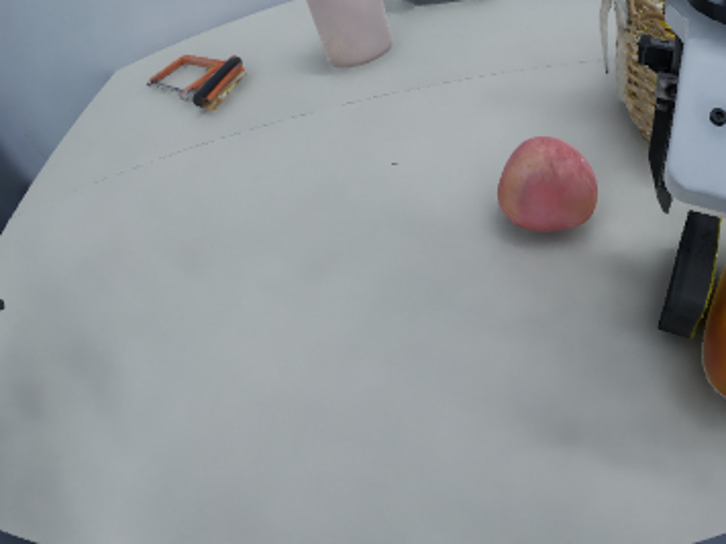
1. How far does the camera sit from the point at (378, 510), in centimeters? Number only.
21.6
2. Of the point at (359, 29) and the pink peach located at (545, 194), which is a longer way from the camera?
point at (359, 29)
3. In three-dimensional space, how far apart are the point at (378, 510) and the point at (359, 29), in centimeters? Number only.
43.6
4. What's the distance from my viewpoint to the point at (117, 465), in centimeters? Number only.
28.0
